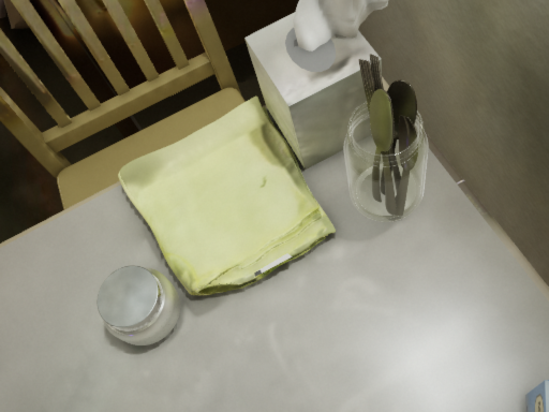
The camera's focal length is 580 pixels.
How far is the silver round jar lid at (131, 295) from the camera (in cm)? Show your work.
Actual span ≈ 6.6 cm
Edge pixels: (106, 322), (153, 274)
Apparent span = √((153 - 106)² + (322 - 274)²) = 67 px
Distance = focal length × actual span / apparent span = 580 × 6.6 / 67 = 57.1 cm
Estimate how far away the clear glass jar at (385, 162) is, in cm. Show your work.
Actual span ≈ 8.1 cm
Edge pixels: (344, 158), (426, 167)
Apparent span = √((426 - 344)² + (167 - 158)²) = 82 px
Distance = focal length × actual span / apparent span = 580 × 8.1 / 82 = 57.3 cm
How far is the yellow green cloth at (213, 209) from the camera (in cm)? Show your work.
Actual span ≈ 18.2 cm
Edge pixels: (157, 241), (297, 163)
Apparent span = √((297 - 157)² + (241 - 163)²) = 160 px
Distance = focal length × actual span / apparent span = 580 × 18.2 / 160 = 66.0 cm
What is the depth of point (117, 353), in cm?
63.4
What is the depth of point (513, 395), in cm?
54.6
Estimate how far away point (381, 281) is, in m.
0.62
